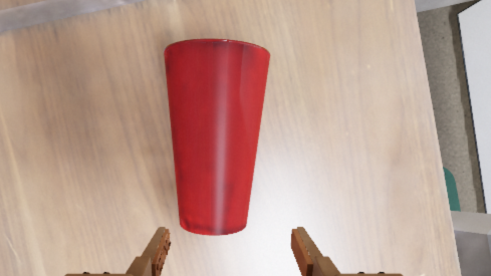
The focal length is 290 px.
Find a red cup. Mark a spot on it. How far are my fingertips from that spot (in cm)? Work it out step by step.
Where the fingertips would meet: at (231, 238), depth ≈ 17.3 cm
Red cup: at (223, 144), depth ≈ 19.7 cm
Ahead = object depth - fingertip depth = 19.7 - 17.3 = 2.4 cm
Right of the fingertips ≈ -0.5 cm
Down from the fingertips ≈ -5.9 cm
Straight-line distance = √(ahead² + right² + down²) = √(2.4² + (-0.5)² + (-5.9)²) = 6.4 cm
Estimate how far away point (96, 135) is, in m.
0.26
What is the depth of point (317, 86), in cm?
26.5
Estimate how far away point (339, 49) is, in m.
0.26
